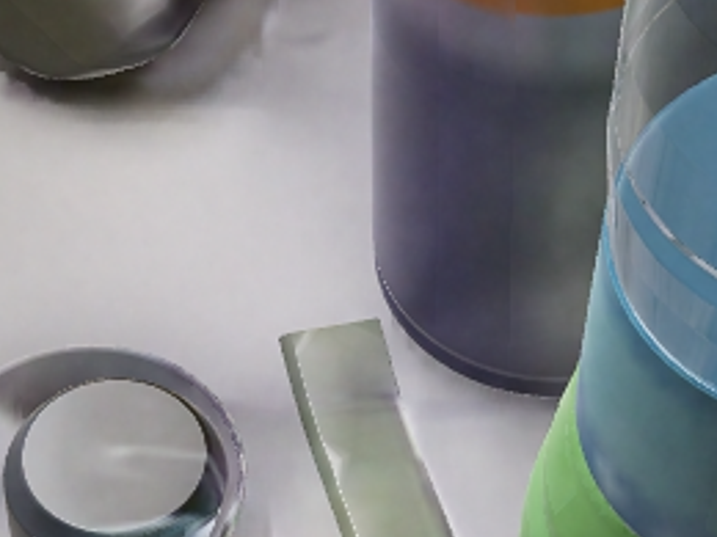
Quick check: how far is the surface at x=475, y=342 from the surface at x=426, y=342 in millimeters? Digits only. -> 12
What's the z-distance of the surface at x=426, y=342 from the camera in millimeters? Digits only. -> 738
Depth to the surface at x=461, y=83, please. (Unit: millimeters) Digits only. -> 684
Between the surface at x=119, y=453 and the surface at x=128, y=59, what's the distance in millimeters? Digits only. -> 89
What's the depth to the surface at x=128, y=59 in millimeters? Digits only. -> 759
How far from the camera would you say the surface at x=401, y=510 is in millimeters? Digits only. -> 722
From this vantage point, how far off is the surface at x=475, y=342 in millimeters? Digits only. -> 728
